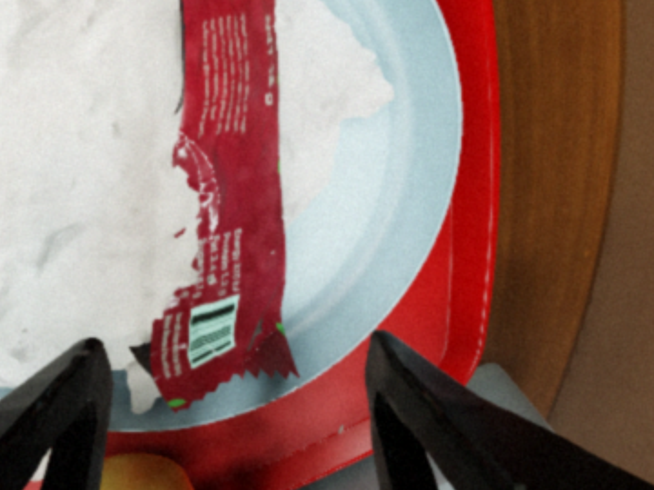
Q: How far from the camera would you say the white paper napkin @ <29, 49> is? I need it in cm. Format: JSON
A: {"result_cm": 7.9}
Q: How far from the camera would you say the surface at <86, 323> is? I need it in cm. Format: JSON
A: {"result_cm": 11.9}
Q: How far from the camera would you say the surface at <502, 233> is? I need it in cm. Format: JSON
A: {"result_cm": 23.1}
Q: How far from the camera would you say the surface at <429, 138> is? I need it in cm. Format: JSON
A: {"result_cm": 15.7}
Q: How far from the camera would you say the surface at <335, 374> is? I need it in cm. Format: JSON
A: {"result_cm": 21.8}
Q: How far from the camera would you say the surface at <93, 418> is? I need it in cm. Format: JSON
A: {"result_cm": 8.1}
